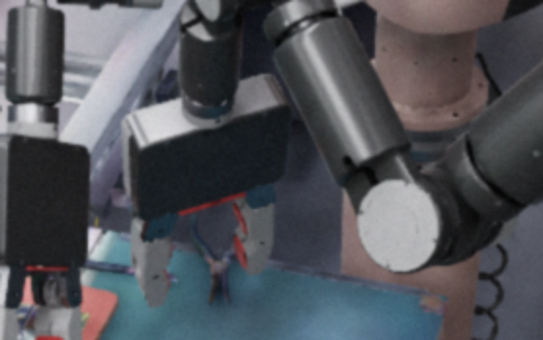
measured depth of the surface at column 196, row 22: 1.145 metres
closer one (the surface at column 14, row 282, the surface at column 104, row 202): the surface at column 14, row 282
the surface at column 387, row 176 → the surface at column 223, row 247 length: 1.571 metres
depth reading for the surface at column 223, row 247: 2.635 metres
